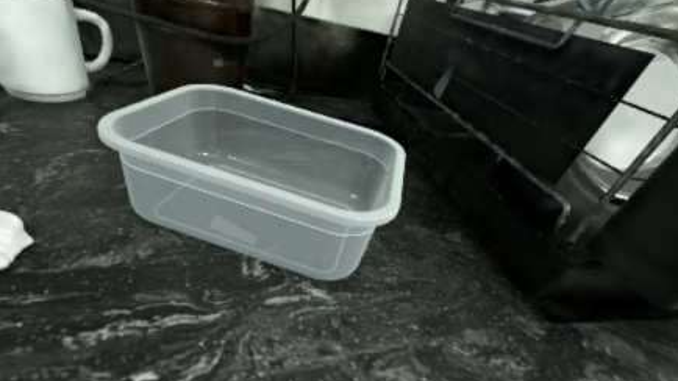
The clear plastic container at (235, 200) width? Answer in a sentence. The clear plastic container at (235, 200) has a width of 17 centimetres.
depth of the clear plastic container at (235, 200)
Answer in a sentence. The distance between the camera and the clear plastic container at (235, 200) comes out to 18 centimetres.
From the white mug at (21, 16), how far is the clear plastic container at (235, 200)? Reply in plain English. Straight-line distance, the white mug at (21, 16) to the clear plastic container at (235, 200): 28 centimetres.
